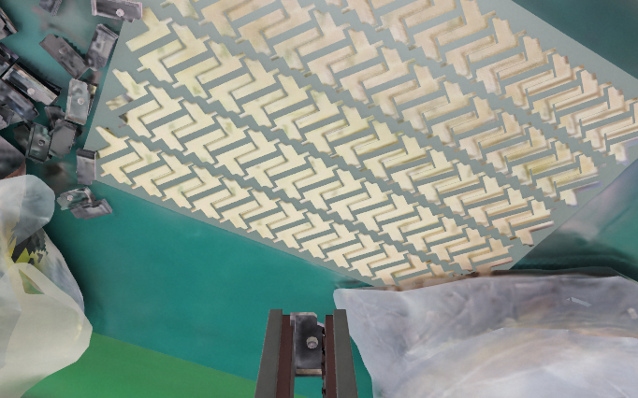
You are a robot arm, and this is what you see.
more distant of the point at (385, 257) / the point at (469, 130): The point at (385, 257).
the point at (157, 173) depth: 25cm.
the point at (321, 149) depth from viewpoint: 24cm.
